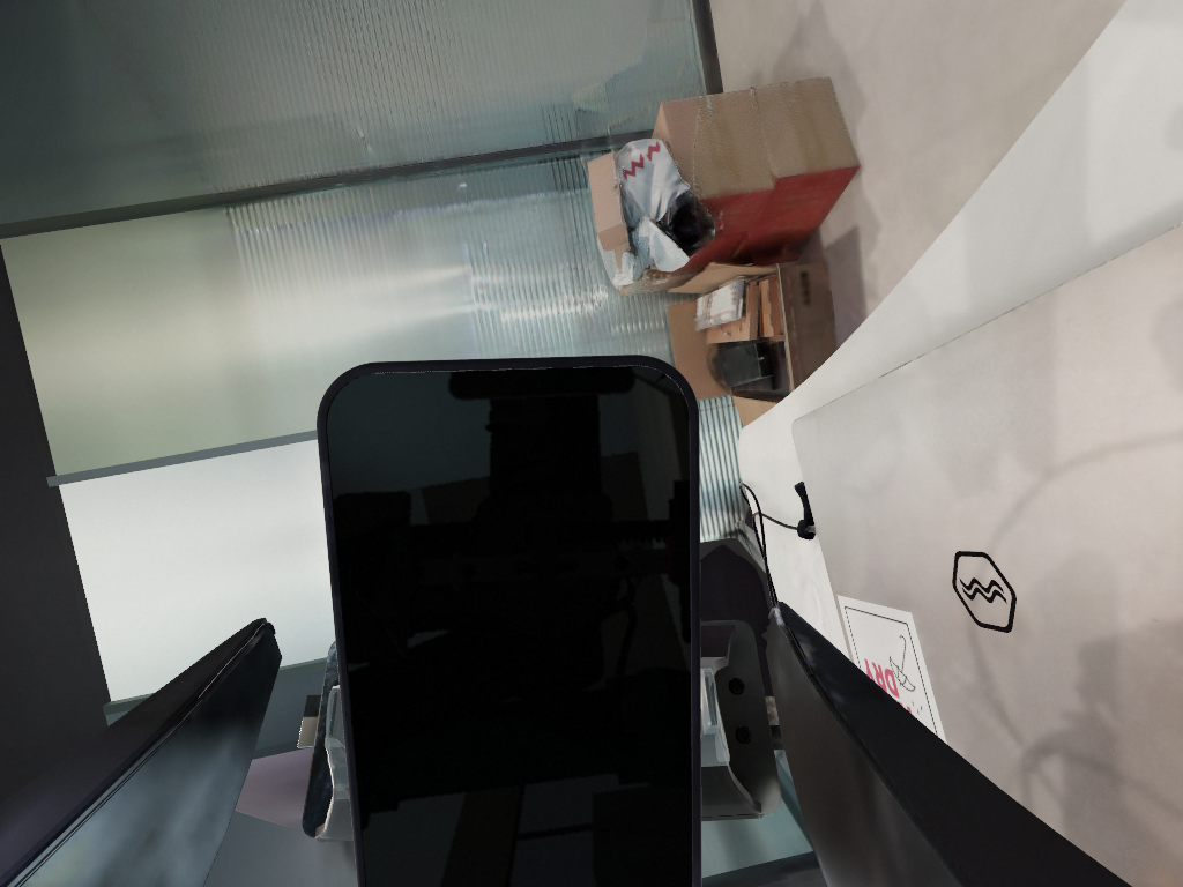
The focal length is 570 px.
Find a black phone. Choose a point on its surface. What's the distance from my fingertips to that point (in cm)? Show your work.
Where the fingertips would meet: at (522, 636), depth: about 10.5 cm
Black phone: at (460, 724), depth: about 12.7 cm
Ahead = object depth - fingertip depth = 12.7 - 10.5 = 2.2 cm
Right of the fingertips: about -1.7 cm
Down from the fingertips: about 2.7 cm
Distance = sqrt(ahead^2 + right^2 + down^2) = sqrt(2.2^2 + (-1.7)^2 + 2.7^2) = 3.9 cm
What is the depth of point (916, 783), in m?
0.065
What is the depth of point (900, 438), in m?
0.302
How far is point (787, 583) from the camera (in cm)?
56.5
